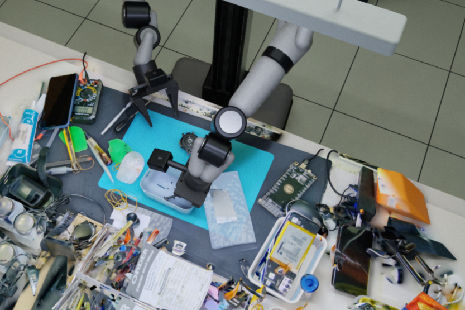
the order slip at (183, 279) length: 0.5 feet
greater camera distance (the order slip at (183, 279), the dark circuit board at (299, 185)): the dark circuit board
the order slip at (183, 279) width, estimated: 0.3 feet
the opened phone at (271, 270) depth from viewpoint: 3.9 feet
the opened phone at (271, 270) distance from the dark circuit board at (299, 185): 0.7 feet
